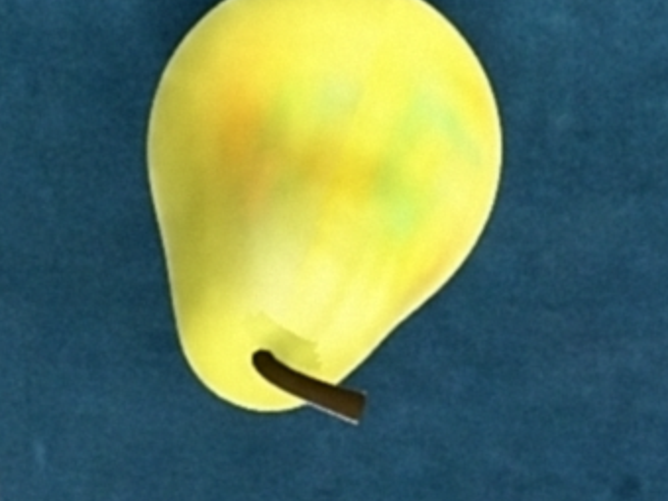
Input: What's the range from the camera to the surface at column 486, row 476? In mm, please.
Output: About 251 millimetres.
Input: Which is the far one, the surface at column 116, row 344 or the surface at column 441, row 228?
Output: The surface at column 116, row 344.
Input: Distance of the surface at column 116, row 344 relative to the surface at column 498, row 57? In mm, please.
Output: About 129 millimetres.
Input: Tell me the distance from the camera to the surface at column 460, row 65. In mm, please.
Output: About 143 millimetres.
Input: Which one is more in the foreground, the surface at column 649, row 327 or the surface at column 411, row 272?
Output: The surface at column 411, row 272.
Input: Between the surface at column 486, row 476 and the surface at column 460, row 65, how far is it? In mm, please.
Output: About 148 millimetres.
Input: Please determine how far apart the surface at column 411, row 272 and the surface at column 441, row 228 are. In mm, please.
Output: About 10 millimetres.
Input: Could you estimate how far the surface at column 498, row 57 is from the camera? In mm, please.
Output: About 191 millimetres.
